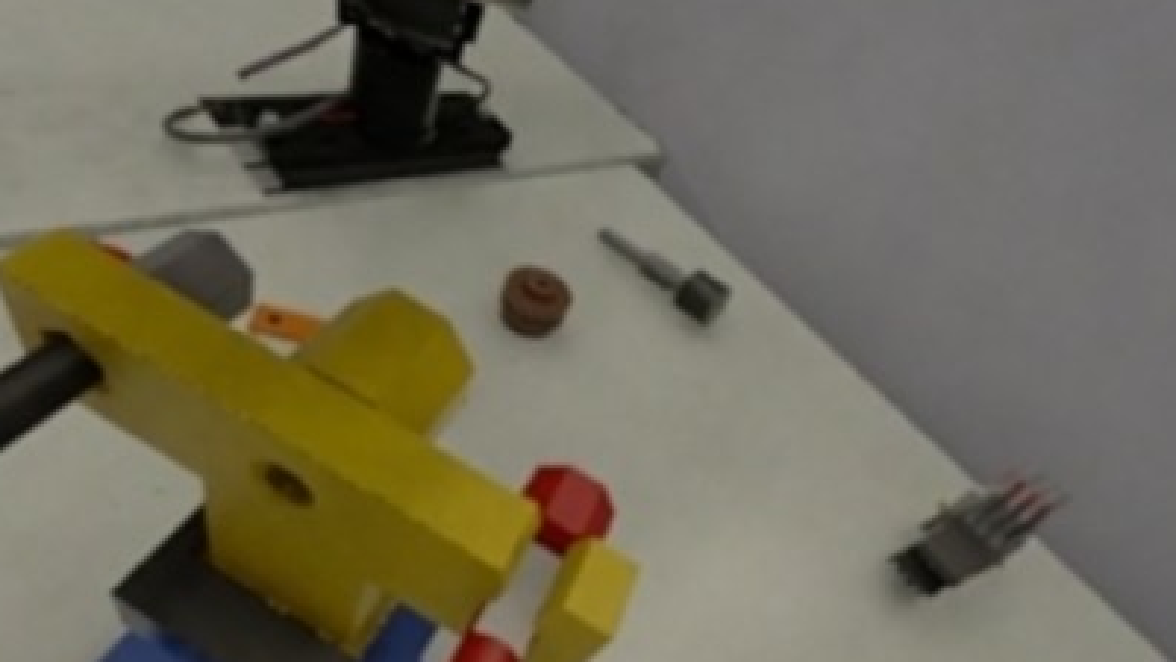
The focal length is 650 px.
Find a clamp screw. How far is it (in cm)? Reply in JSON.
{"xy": [704, 286], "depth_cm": 45.8}
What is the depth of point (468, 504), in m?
0.116
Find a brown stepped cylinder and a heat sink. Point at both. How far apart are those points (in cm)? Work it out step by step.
Brown stepped cylinder: pixel (536, 292), depth ~ 39.9 cm
Heat sink: pixel (962, 542), depth ~ 34.1 cm
Offset in the image plane ~ 26.5 cm
Depth offset = 39.9 - 34.1 = 5.8 cm
Distance = sqrt(offset in the image plane**2 + depth offset**2) = sqrt(26.5**2 + 5.8**2) = 27.1 cm
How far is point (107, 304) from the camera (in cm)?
12.1
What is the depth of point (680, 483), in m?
0.378
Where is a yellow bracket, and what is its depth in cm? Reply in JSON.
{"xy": [363, 516], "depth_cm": 11.9}
